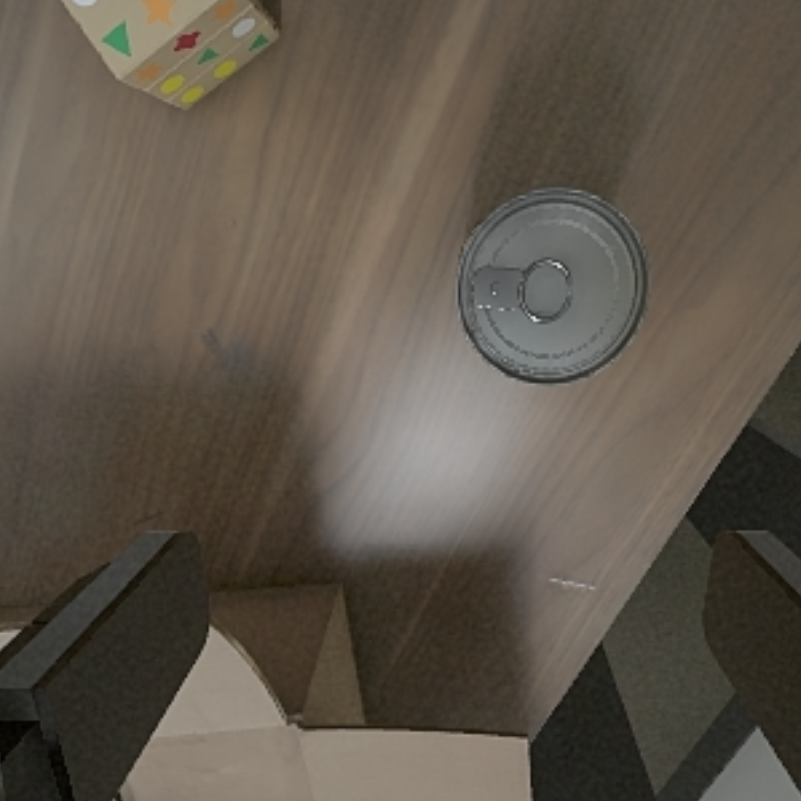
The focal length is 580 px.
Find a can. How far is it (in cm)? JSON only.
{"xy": [553, 296], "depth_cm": 20.2}
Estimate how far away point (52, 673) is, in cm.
6.2
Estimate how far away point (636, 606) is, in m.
1.37
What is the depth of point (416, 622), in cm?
36.0
